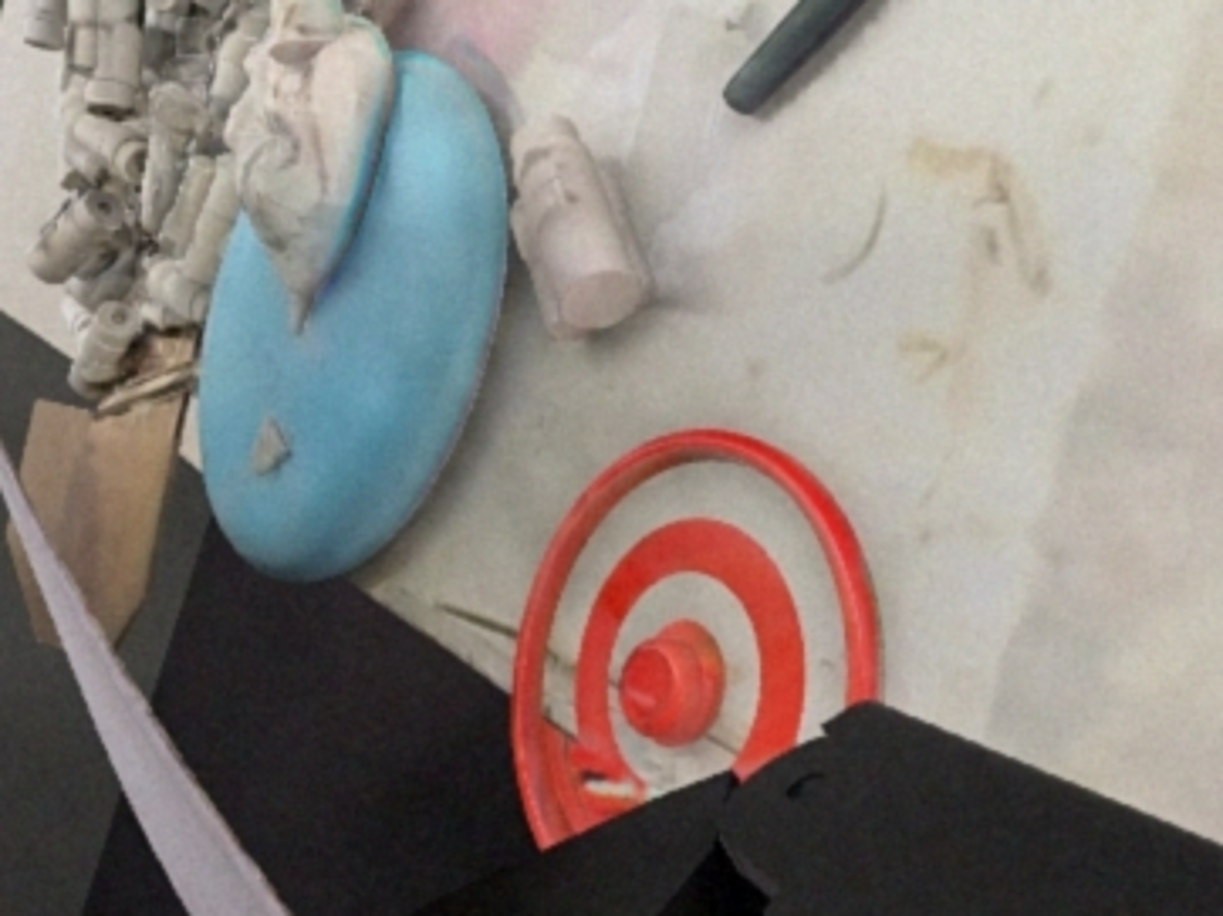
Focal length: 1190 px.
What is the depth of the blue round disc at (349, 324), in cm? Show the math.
Actual size ~ 17.2 cm
Endpoints: (266, 574), (437, 61)
Size in pixels = sqrt((437 - 266)**2 + (574 - 61)**2) = 541 px
Distance from the camera = focal length * actual size / size in pixels = 1190 * 17.2 / 541 = 37.8 cm
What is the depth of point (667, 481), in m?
0.29
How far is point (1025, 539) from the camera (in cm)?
21.3
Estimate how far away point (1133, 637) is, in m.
0.20
